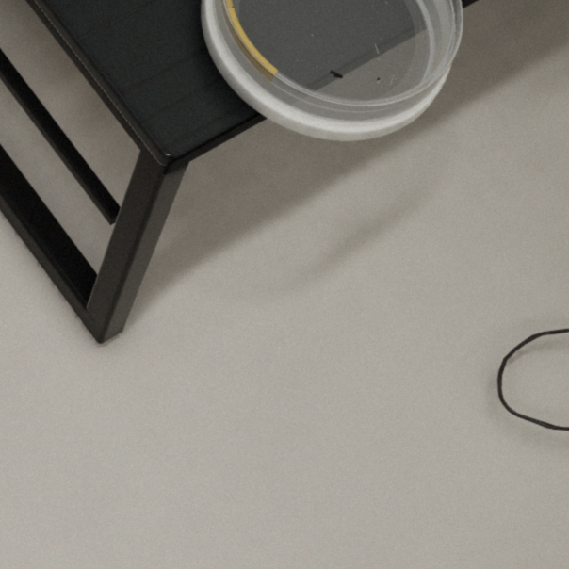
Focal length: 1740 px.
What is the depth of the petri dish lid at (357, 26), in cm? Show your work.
Actual size ≈ 8.9 cm
Edge pixels: (217, 26), (463, 26)
Apparent size = 463 - 217 = 246 px
Depth = focal length × actual size / apparent size = 1740 × 8.9 / 246 = 63.0 cm
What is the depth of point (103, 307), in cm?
71.1
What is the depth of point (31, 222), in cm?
73.7
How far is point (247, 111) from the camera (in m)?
0.61
